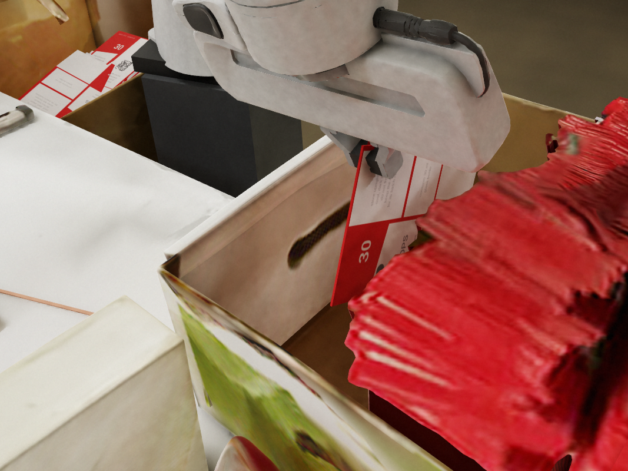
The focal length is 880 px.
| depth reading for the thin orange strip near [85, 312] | 74.3 centimetres. |
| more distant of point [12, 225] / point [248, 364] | Point [12, 225]. |
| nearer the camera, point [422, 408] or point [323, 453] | Point [422, 408]. |
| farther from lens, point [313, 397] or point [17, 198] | Point [17, 198]. |
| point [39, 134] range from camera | 96.2 centimetres. |
